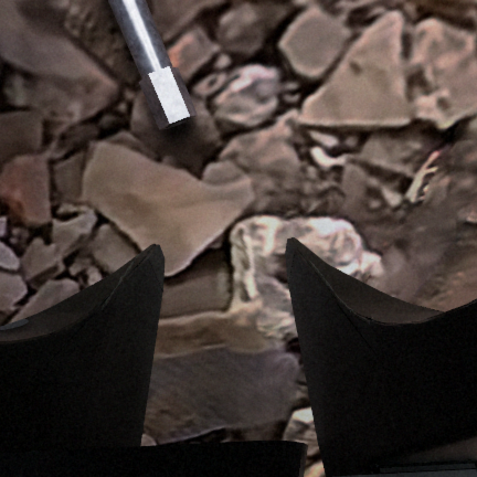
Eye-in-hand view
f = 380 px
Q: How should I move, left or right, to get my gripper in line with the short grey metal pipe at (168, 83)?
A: left
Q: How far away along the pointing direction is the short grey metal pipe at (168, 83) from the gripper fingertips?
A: 6.7cm
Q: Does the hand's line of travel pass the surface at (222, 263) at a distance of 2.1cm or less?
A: no
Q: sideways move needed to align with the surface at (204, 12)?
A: left by 0.6cm
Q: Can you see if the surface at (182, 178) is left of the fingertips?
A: yes
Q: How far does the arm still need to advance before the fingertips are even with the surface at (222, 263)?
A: 2.1cm
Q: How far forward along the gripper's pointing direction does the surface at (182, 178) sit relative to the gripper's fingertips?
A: 5.2cm
